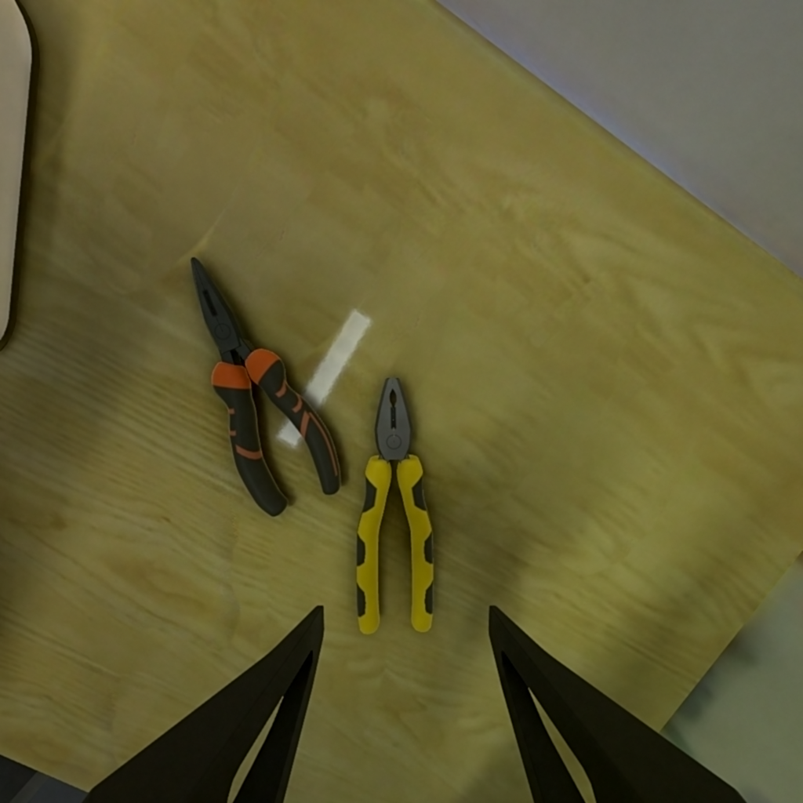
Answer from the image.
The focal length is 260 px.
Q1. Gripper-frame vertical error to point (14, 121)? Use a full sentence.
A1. From the hand camera's perspective, point (14, 121) is offset from the gripper centerline by 25 cm up.

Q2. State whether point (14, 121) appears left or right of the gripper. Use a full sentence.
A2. From the hand's current position, point (14, 121) is to the left.

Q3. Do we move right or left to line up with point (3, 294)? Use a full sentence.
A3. To reach point (3, 294), the hand has to go left.

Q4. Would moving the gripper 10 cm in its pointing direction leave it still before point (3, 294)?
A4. nope

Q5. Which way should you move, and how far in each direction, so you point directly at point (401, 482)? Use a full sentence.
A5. Relative to where the gripper currently aims, point (401, 482) lies 0 cm to the left and 4 cm up.

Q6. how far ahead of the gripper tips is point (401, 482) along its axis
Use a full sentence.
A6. Along the gripper's pointing direction, point (401, 482) lies ahead of the fingertips by 6 cm.

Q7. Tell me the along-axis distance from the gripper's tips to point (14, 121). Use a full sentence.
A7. Only counting the approach direction, point (14, 121) is forward of the fingertip plane by 5 cm.

